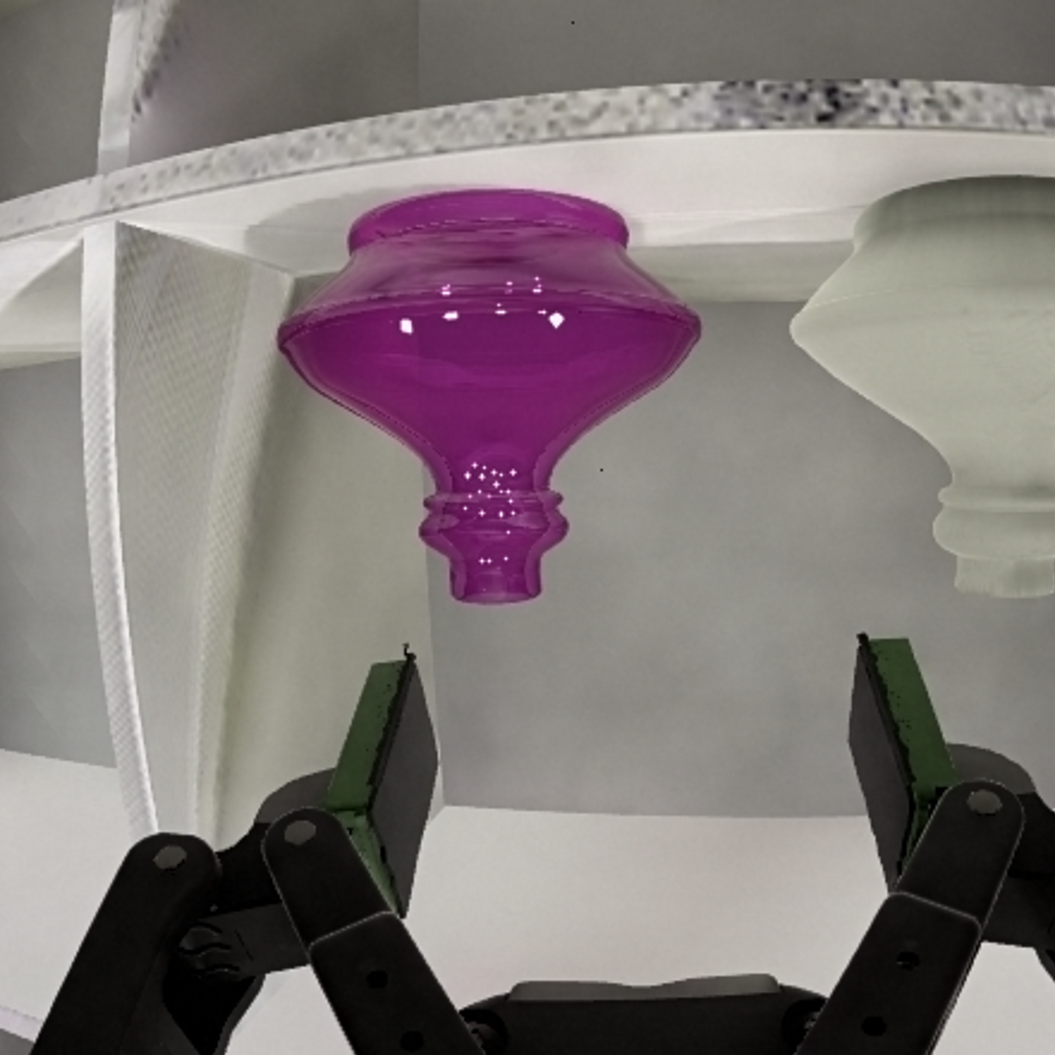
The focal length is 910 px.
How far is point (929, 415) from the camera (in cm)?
26.6
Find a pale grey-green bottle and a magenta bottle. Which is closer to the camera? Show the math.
Pale grey-green bottle: pixel (986, 302), depth ≈ 21.6 cm
Magenta bottle: pixel (544, 357), depth ≈ 25.1 cm
Depths: 21.6 < 25.1
Closer to the camera: pale grey-green bottle
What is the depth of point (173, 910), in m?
0.099
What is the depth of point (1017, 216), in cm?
22.9
